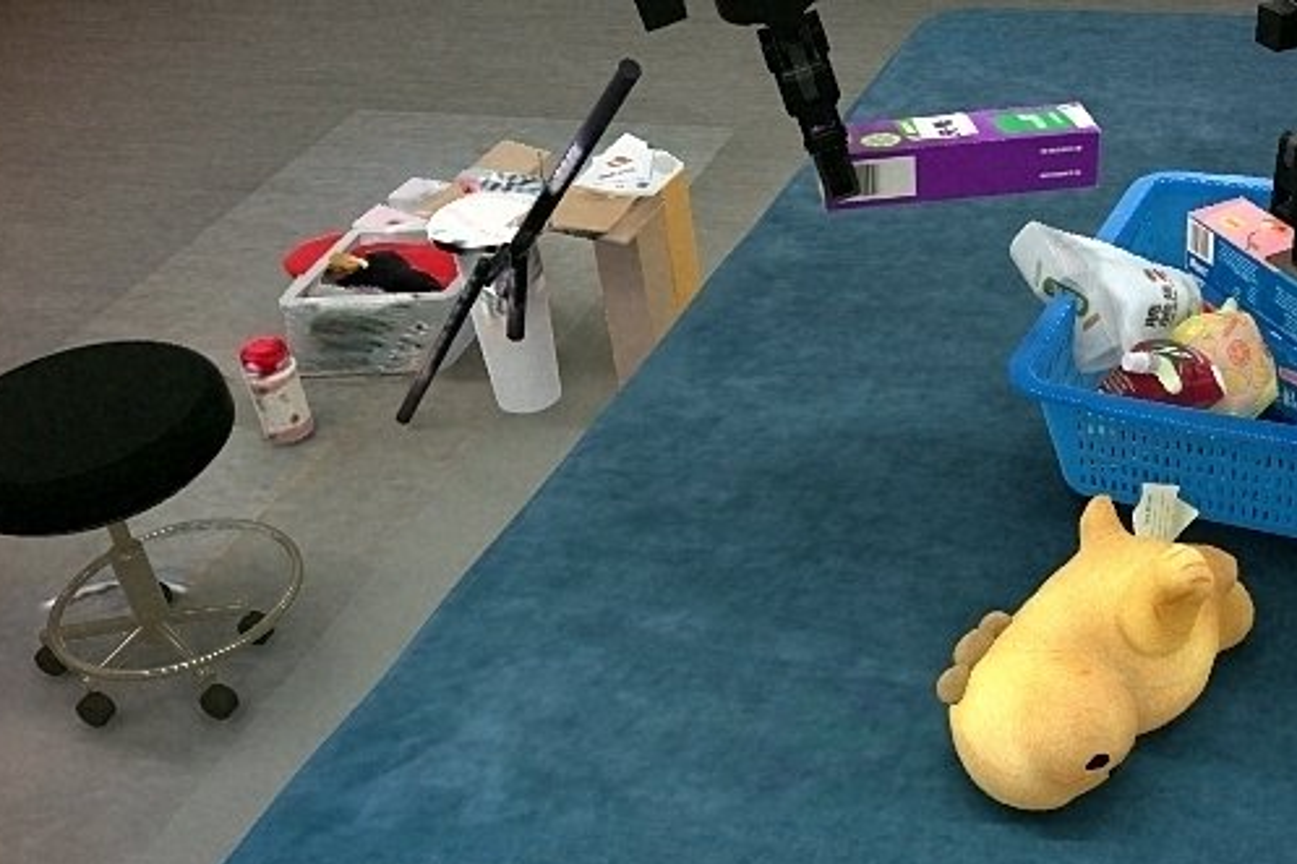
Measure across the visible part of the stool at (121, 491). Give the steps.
Actual size ≈ 51.0 cm
Edges: (64, 349), (212, 717)
Size in the image = √((212 - 64)² + (717 - 349)²) = 397 px
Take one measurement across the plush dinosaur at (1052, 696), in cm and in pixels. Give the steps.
Actual size ≈ 17.5 cm
Edges: (976, 780), (1193, 545)
Size in the image = √((1193 - 976)² + (780 - 545)²) = 320 px
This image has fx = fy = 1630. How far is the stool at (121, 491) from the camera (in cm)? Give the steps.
Distance from the camera = focal length × actual size / size in the image = 1630 × 51.0 / 397 = 209.4 cm
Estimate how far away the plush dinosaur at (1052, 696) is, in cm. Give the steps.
Distance from the camera = focal length × actual size / size in the image = 1630 × 17.5 / 320 = 89.1 cm
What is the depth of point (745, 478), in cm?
120.1
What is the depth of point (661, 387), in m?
1.31
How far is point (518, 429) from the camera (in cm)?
266.1
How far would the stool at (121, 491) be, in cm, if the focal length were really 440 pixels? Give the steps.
Distance from the camera = focal length × actual size / size in the image = 440 × 51.0 / 397 = 56.5 cm
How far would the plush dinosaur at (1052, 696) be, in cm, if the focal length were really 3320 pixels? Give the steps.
Distance from the camera = focal length × actual size / size in the image = 3320 × 17.5 / 320 = 181.6 cm
